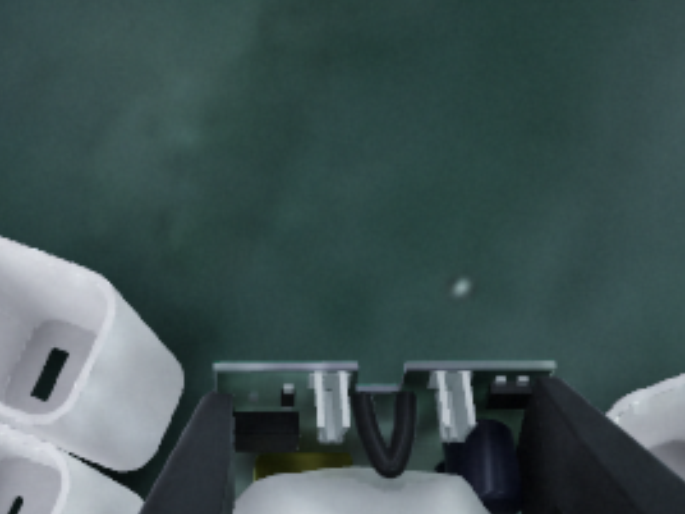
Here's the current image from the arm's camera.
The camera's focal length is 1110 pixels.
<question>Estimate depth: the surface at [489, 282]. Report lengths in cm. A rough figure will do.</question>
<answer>approx. 25 centimeters</answer>
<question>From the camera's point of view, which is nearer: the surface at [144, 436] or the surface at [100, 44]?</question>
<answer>the surface at [144, 436]</answer>
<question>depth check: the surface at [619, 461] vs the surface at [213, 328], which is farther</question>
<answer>the surface at [213, 328]</answer>
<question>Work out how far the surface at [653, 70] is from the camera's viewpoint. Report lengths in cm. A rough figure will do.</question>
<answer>approx. 26 centimeters</answer>
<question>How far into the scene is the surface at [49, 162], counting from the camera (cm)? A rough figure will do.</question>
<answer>approx. 27 centimeters</answer>
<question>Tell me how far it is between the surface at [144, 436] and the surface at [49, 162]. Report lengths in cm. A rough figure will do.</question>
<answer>approx. 8 centimeters</answer>
